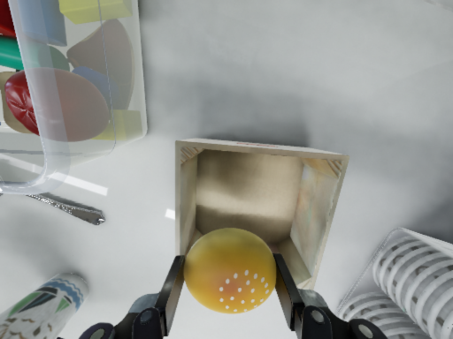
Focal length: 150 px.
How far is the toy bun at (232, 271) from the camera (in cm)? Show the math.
Actual size ≈ 6.4 cm
Edge pixels: (184, 271), (275, 271)
Apparent size = 275 − 184 = 91 px
Distance = focal length × actual size ÷ apparent size = 150 × 6.4 ÷ 91 = 10.5 cm
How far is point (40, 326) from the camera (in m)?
0.18
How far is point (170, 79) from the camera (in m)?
0.17
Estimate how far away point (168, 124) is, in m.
0.18
